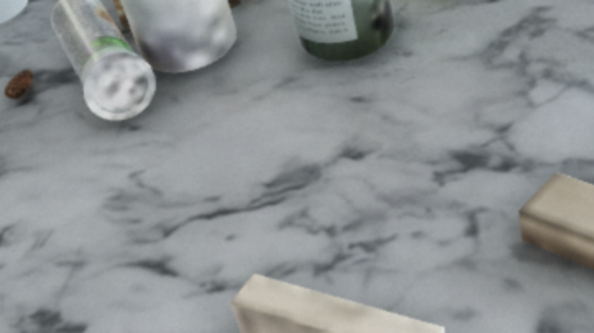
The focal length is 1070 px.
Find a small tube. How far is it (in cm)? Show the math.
Position in the image: (69, 25)
Endpoints: (62, 45), (109, 16)
Size in the image = sqrt((109 - 62)**2 + (45 - 16)**2) = 55 px
Physical size ~ 2.7 cm
Depth = focal length * physical size / size in the image = 1070 * 2.7 / 55 = 52.5 cm
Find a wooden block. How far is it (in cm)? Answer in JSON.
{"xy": [580, 214], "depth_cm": 38.0}
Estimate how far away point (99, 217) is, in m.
0.45
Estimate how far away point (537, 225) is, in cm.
38.5
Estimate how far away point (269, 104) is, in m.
0.50
